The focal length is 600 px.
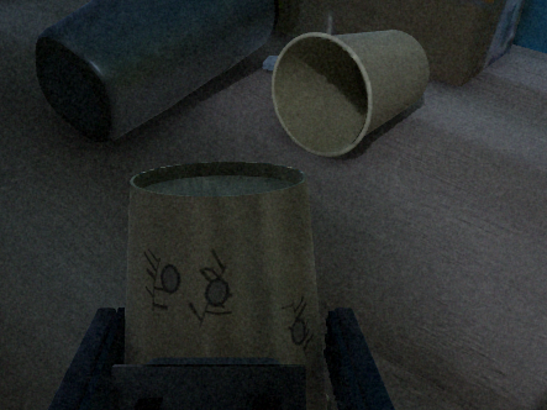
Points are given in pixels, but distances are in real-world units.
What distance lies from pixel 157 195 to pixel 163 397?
83mm

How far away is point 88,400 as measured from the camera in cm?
14.9

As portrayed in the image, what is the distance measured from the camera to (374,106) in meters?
0.337

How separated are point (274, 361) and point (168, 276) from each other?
0.224 feet

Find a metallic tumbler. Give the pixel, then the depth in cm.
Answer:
[108,87], 32.8 cm

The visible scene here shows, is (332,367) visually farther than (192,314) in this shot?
Yes

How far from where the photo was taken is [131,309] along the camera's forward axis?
0.173 m

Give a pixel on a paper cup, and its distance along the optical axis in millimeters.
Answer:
(321, 75), 397 millimeters

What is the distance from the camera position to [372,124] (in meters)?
0.346

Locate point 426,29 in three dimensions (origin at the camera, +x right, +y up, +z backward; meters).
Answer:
(0.110, 0.126, -0.435)

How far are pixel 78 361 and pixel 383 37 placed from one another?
27.6 centimetres

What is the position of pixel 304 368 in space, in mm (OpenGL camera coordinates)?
(4, -23, -83)

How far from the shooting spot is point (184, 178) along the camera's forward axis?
0.201m

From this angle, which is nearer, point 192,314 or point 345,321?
point 192,314

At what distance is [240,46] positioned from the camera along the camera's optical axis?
0.406 metres

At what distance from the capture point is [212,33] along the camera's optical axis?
37.8cm

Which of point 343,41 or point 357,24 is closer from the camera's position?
point 343,41

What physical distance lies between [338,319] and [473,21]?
0.303 metres

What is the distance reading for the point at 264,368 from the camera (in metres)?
0.083
